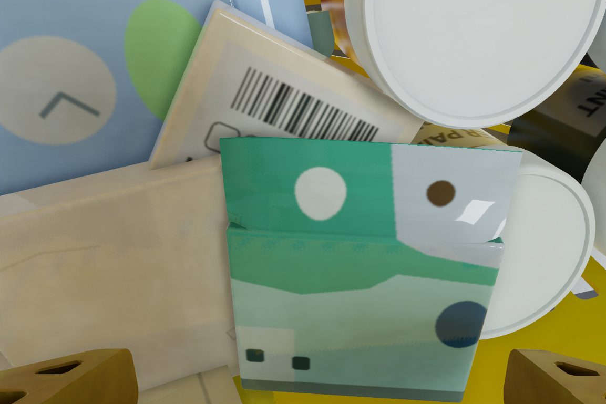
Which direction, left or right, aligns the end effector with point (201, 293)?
left
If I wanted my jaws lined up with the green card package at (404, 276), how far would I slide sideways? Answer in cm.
1.9 right
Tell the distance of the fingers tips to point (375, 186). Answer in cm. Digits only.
4.0
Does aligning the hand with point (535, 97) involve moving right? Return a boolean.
True
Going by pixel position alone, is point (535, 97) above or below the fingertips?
Above
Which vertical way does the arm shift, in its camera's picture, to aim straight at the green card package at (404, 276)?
up
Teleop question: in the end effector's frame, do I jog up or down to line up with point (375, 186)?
up
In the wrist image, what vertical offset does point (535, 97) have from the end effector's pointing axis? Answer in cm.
4.9 up
